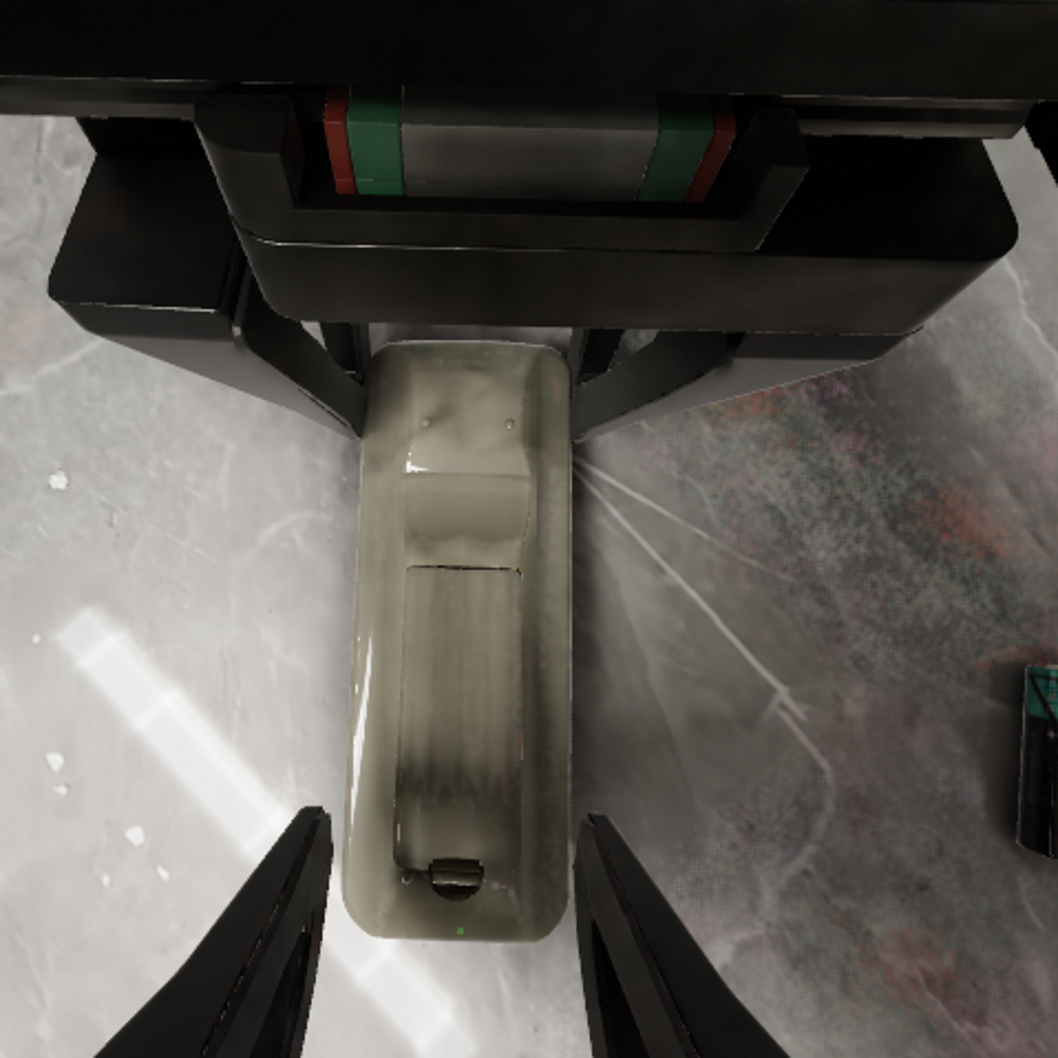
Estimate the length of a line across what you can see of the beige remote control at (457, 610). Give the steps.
Real span ≈ 12.6 cm
Edge pixels: (454, 942), (460, 340)
Span in pixels = √((460 − 454)² + (942 − 340)²) = 602 px
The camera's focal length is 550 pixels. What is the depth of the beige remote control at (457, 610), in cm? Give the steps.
Distance = focal length × real span ÷ span in pixels = 550 × 12.6 ÷ 602 = 11.5 cm
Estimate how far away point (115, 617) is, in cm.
14.1
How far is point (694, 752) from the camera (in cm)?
13.7
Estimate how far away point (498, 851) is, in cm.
10.4
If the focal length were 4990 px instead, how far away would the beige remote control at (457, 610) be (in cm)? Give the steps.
Distance = focal length × real span ÷ span in pixels = 4990 × 12.6 ÷ 602 = 104.4 cm
